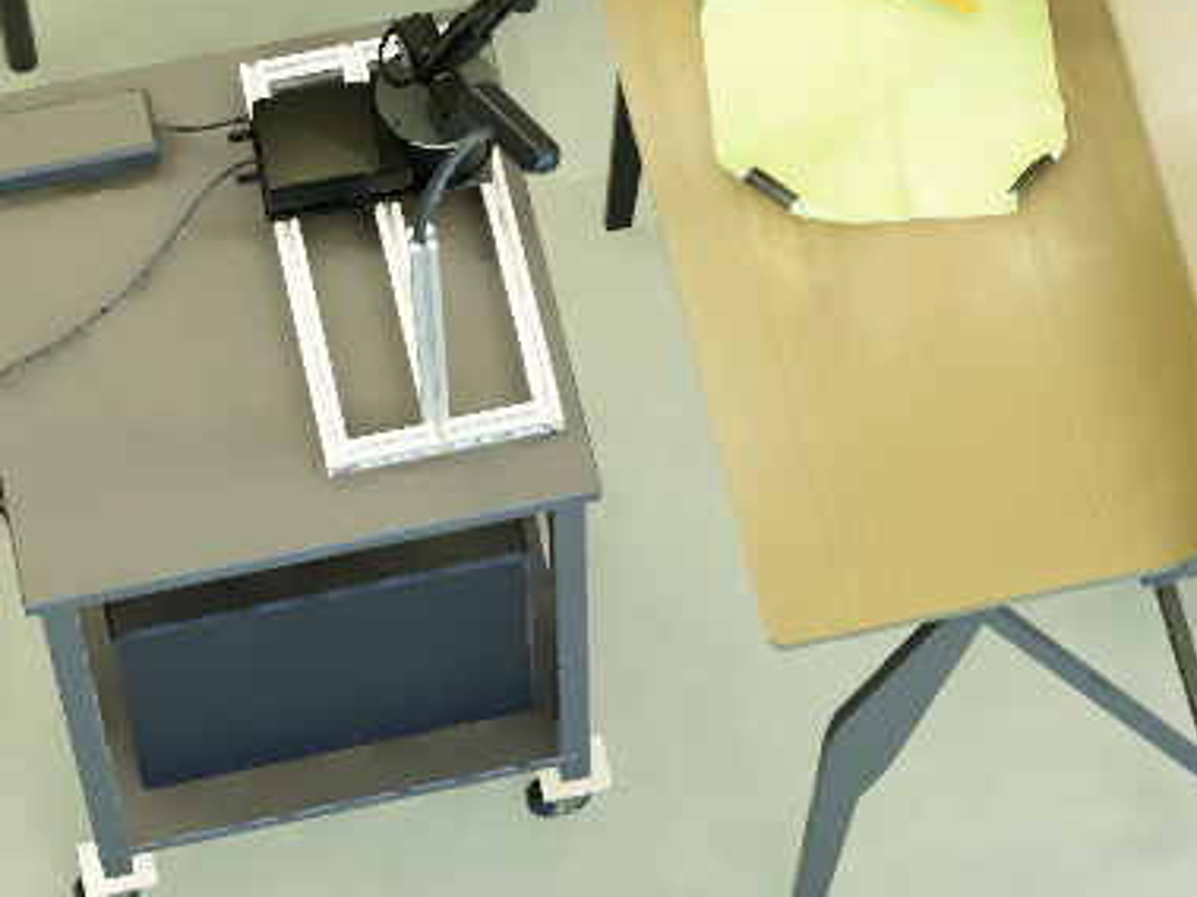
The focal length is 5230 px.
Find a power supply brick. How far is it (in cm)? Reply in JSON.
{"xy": [134, 143], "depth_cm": 430.7}
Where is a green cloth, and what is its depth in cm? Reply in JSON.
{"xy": [914, 74], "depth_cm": 438.3}
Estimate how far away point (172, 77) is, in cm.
437.8
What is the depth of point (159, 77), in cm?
437.8
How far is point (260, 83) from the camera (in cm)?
435.3
